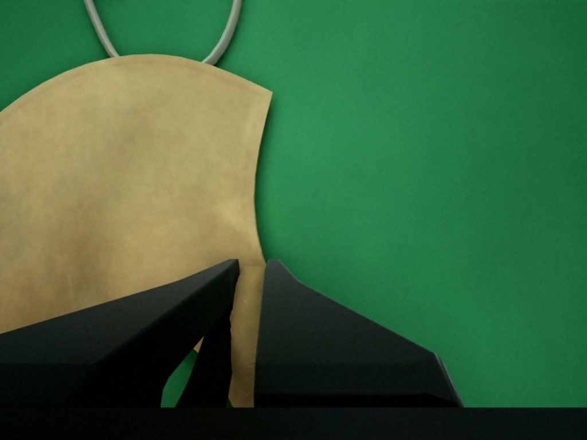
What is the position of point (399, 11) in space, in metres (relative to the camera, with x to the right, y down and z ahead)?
(0.037, -0.072, 0.137)

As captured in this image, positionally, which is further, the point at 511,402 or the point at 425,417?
the point at 511,402

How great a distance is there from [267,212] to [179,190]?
2.8 centimetres

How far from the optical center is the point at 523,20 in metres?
0.14

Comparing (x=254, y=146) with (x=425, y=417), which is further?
(x=254, y=146)

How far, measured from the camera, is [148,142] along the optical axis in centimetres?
12.2

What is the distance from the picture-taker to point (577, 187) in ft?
0.42

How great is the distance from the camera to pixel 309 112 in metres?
0.13

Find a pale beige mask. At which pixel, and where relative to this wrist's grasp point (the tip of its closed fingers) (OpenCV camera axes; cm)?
(216,51), offset (-1.4, -7.3, 1.6)

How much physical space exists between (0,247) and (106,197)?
0.113 feet

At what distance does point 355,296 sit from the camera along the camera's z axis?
123 millimetres

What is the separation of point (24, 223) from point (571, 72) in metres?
0.18

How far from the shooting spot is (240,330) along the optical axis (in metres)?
0.10

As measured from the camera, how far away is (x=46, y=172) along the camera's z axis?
121 mm

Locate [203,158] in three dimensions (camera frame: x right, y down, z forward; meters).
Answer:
(-0.028, -0.019, 0.122)

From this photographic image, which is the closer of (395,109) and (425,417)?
(425,417)

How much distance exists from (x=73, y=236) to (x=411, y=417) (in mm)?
113

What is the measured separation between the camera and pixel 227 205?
12.0 centimetres
